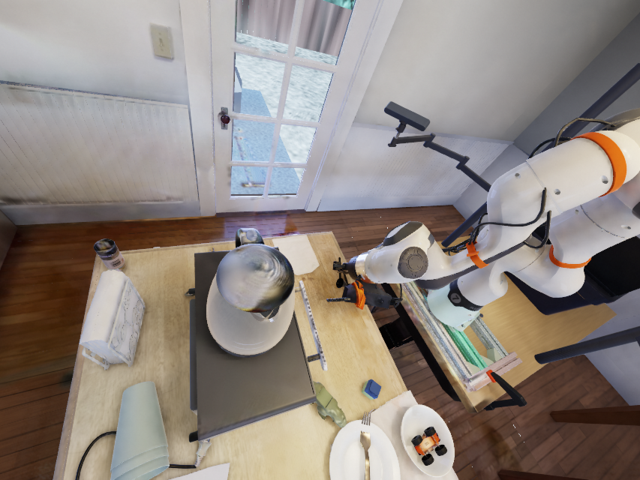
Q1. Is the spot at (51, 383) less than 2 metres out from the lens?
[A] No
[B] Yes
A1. [B] Yes

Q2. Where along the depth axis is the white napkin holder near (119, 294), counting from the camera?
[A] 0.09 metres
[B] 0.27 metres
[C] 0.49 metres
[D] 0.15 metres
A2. [C] 0.49 metres

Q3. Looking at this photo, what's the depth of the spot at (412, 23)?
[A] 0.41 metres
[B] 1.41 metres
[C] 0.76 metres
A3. [B] 1.41 metres

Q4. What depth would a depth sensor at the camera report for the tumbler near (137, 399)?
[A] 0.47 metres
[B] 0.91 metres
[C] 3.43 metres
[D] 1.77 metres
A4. [A] 0.47 metres

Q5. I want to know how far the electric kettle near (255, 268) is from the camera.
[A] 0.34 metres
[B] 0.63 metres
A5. [A] 0.34 metres

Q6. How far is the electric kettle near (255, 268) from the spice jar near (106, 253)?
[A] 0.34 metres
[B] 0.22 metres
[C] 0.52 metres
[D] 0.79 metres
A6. [C] 0.52 metres

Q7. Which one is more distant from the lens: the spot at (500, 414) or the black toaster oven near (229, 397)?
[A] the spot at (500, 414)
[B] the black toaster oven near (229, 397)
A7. [A] the spot at (500, 414)

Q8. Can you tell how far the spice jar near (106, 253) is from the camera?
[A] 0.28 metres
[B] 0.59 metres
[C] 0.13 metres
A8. [B] 0.59 metres

